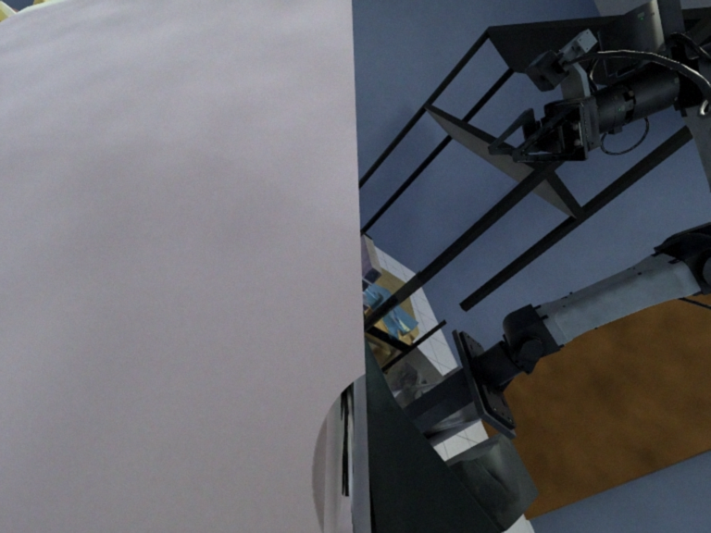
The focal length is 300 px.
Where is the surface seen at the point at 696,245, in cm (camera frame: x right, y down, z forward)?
(48.1, -2.9, 42.6)

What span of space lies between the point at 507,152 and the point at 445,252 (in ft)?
1.939

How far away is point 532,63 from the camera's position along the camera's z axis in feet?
1.333

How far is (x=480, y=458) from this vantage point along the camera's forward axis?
657 mm

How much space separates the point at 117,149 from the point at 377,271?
0.338 meters

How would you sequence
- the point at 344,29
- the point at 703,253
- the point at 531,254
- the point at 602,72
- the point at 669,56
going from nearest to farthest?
the point at 344,29 < the point at 669,56 < the point at 703,253 < the point at 531,254 < the point at 602,72

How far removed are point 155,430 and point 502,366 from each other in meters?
0.608

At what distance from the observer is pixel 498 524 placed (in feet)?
1.974

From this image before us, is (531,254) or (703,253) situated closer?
(703,253)

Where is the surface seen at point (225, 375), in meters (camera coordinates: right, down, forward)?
(-0.008, 0.007, 0.018)

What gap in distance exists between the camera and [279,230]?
0.079 feet

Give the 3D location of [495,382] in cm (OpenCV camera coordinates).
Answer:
(25.4, 21.0, 54.6)

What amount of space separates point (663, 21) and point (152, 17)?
56.3cm

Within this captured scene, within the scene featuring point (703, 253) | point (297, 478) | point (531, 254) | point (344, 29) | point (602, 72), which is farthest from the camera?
point (602, 72)

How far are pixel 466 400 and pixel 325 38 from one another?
653 mm

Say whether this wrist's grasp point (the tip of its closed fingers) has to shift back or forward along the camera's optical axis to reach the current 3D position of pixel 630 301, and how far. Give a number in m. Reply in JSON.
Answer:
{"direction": "forward", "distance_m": 0.356}

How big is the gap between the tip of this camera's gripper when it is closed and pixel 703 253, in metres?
0.567

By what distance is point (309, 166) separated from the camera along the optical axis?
0.092ft

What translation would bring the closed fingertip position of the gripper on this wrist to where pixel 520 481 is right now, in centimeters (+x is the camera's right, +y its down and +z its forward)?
(40.9, 50.1, 64.4)

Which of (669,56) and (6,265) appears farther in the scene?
(669,56)

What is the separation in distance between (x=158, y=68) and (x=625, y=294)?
0.602m

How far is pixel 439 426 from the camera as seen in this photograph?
0.918m

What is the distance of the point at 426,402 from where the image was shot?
0.625 m

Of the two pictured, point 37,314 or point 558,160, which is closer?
point 37,314

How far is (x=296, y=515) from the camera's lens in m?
0.014

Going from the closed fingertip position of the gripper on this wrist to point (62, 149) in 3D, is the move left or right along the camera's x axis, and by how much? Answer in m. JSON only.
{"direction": "left", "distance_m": 0.034}

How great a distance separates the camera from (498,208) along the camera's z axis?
962 millimetres
